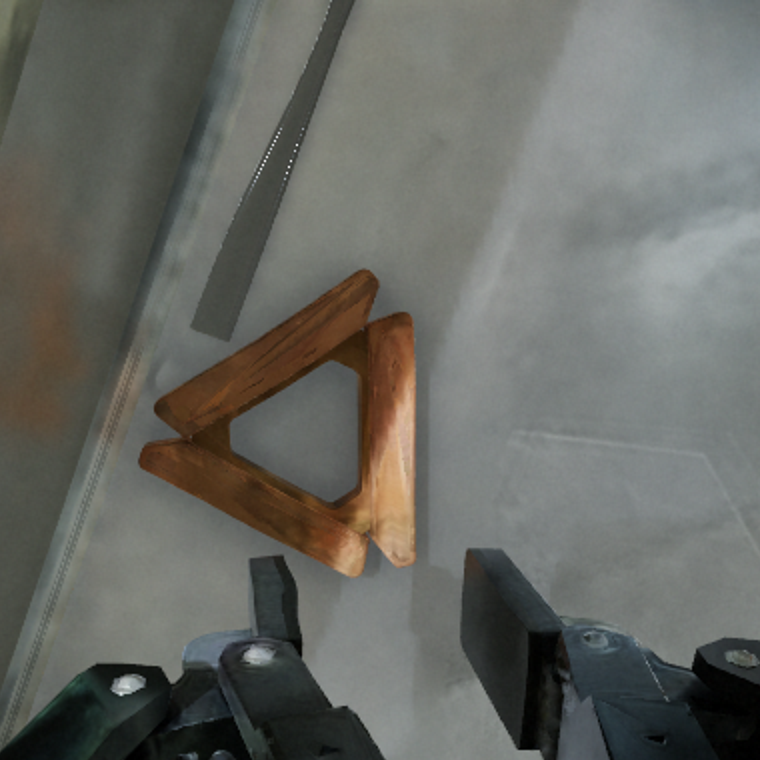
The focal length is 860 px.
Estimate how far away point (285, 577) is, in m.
0.16
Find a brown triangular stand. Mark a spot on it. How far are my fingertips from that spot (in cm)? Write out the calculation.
Where the fingertips would meet: pixel (371, 596), depth ≈ 17.2 cm
Brown triangular stand: pixel (383, 477), depth ≈ 24.9 cm
Forward = object depth - fingertip depth = 24.9 - 17.2 = 7.7 cm
Right of the fingertips ≈ 1.4 cm
Down from the fingertips ≈ -2.4 cm
Straight-line distance = sqrt(forward^2 + right^2 + down^2) = sqrt(7.7^2 + 1.4^2 + (-2.4)^2) = 8.2 cm
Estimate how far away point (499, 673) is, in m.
0.15
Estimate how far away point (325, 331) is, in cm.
24.2
